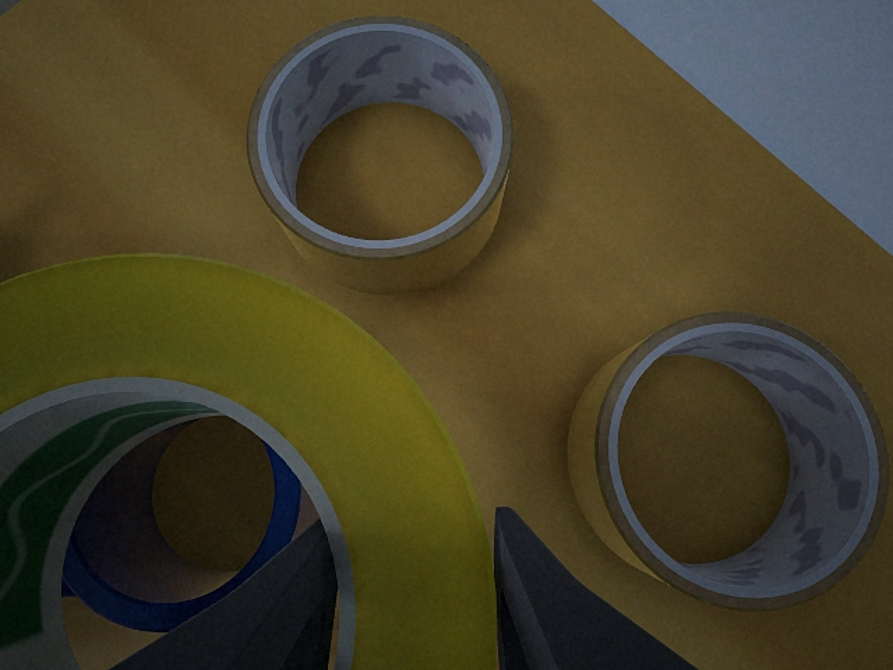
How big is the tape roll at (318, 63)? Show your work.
True size ≈ 9.7 cm
Edges: (309, 34), (467, 266)
Size in the image = √((467 − 309)² + (266 − 34)²) = 281 px
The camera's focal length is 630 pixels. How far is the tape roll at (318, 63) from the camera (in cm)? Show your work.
Distance = focal length × true size / size in the image = 630 × 9.7 / 281 = 21.7 cm
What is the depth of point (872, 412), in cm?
19.6
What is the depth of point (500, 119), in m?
0.215
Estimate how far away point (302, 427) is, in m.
0.112
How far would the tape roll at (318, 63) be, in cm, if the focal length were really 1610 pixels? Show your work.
Distance = focal length × true size / size in the image = 1610 × 9.7 / 281 = 55.6 cm
